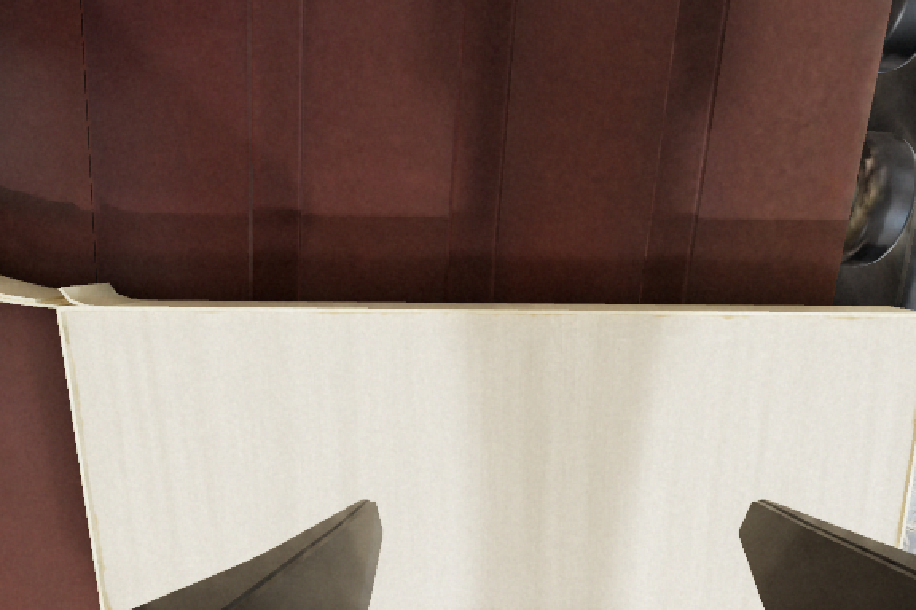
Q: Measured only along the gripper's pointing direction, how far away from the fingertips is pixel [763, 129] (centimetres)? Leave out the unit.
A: 12.7
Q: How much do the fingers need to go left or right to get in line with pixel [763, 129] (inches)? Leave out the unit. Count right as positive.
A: 2.9
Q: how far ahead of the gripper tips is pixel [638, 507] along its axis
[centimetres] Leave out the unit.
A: 4.7
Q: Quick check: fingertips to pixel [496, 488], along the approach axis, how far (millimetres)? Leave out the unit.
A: 51
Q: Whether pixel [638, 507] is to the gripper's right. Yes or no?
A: Yes.
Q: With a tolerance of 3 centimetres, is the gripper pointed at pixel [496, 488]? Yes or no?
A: No.
